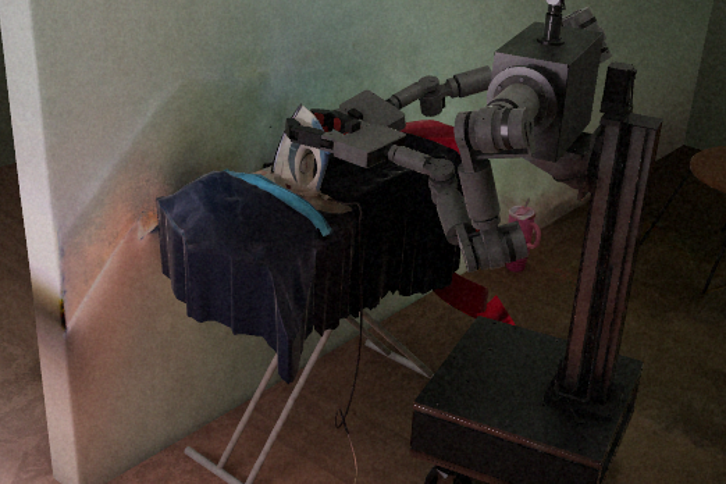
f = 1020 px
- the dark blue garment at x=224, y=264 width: 0.5 m
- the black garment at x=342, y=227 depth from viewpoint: 2.7 m
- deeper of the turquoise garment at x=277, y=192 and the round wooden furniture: the round wooden furniture
